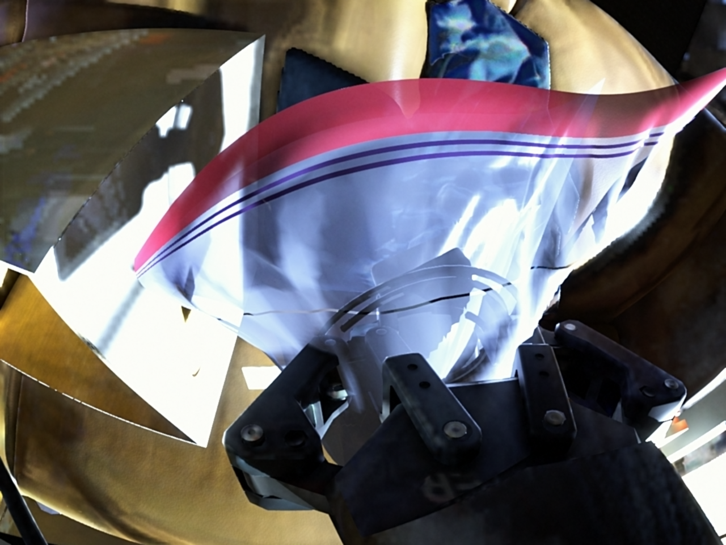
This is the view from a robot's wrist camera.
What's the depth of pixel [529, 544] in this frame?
29 mm.

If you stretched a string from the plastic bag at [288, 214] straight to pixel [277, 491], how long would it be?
77 mm.

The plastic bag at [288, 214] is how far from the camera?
99 mm.

